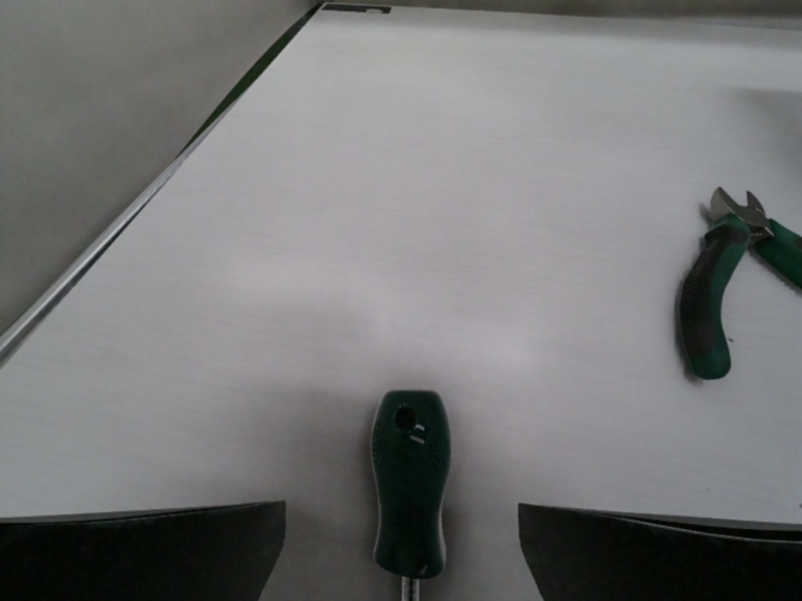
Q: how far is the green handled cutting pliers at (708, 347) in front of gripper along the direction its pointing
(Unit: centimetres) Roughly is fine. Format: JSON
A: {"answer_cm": 6}
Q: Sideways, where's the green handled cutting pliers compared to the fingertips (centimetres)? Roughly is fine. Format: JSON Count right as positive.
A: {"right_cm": 16}
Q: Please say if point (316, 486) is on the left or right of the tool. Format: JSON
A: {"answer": "left"}
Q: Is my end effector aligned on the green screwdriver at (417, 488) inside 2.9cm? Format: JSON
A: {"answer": true}
